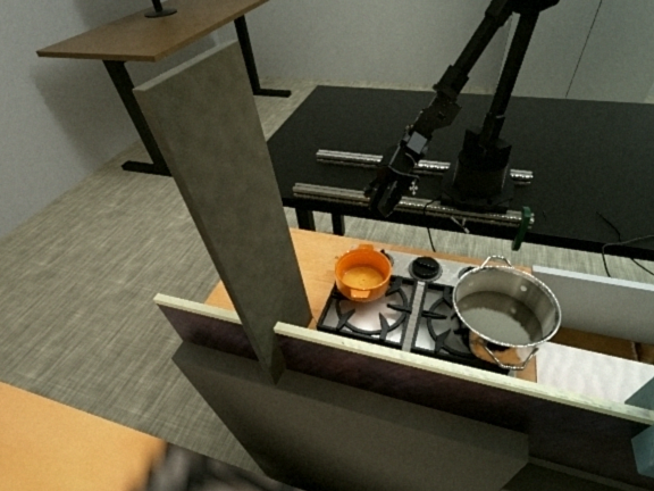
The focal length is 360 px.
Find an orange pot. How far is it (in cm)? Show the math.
Location: (374, 268)
Opposite edges: (335, 272), (390, 272)
Size in the image = 390 - 335 = 55 px
Real size ≈ 9.1 cm
Distance from the camera = focal length * real size / size in the image = 360 * 9.1 / 55 = 59.6 cm
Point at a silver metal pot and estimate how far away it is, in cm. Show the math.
Location: (518, 325)
Opposite edges: (474, 355), (528, 274)
Size in the image = sqrt((528 - 474)^2 + (355 - 274)^2) = 97 px
Real size ≈ 14.7 cm
Distance from the camera = focal length * real size / size in the image = 360 * 14.7 / 97 = 54.6 cm
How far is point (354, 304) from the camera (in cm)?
61.5
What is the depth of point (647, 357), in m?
0.684
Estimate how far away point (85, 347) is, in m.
1.487
